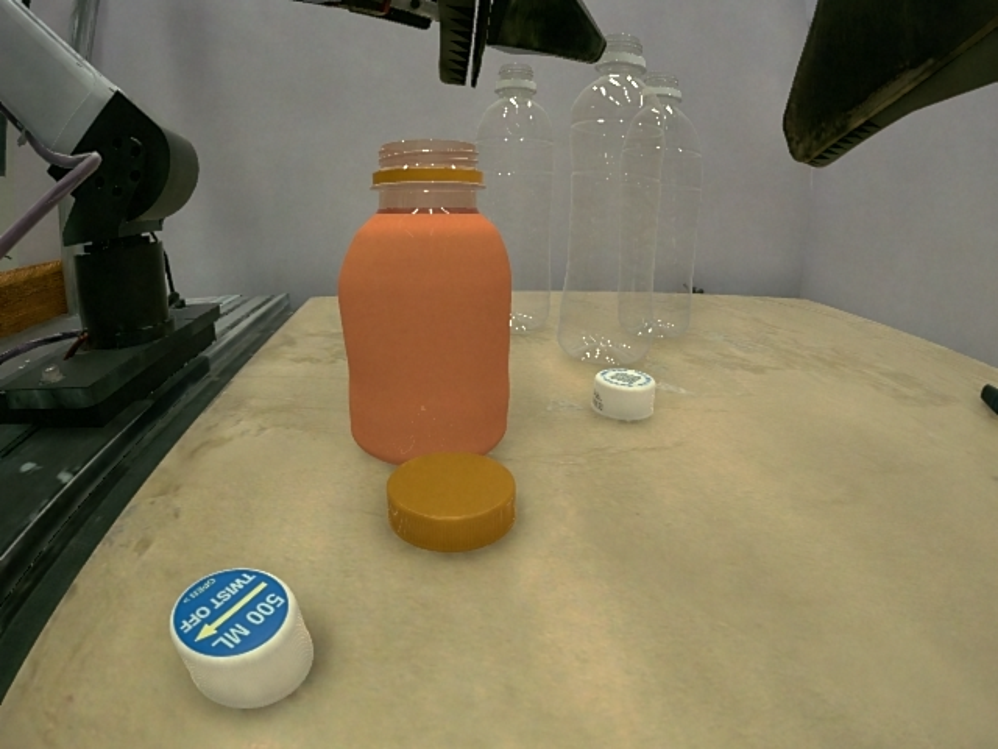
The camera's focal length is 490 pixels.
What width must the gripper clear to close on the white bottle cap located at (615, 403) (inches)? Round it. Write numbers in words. One inch
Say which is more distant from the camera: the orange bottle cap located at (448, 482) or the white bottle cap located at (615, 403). The white bottle cap
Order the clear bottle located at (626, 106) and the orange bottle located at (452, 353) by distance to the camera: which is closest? The orange bottle
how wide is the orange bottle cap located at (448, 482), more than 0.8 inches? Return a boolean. True
